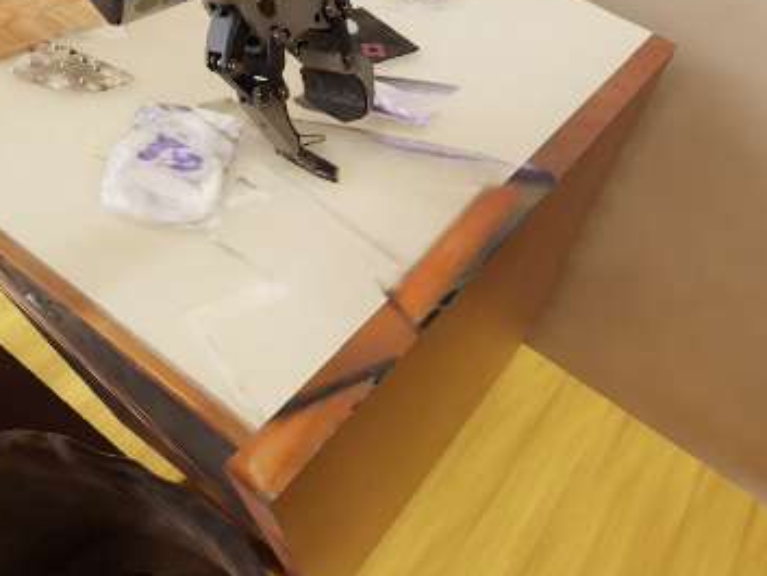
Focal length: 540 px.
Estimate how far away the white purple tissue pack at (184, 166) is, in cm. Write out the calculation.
True size ≈ 7.6 cm
Endpoints: (115, 145), (223, 178)
Apparent size = √((223 − 115)² + (178 − 145)²) = 113 px
Distance from the camera = focal length × true size / apparent size = 540 × 7.6 / 113 = 36.3 cm
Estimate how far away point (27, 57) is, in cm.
41.1
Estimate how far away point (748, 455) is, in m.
1.024
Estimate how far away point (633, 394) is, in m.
1.105
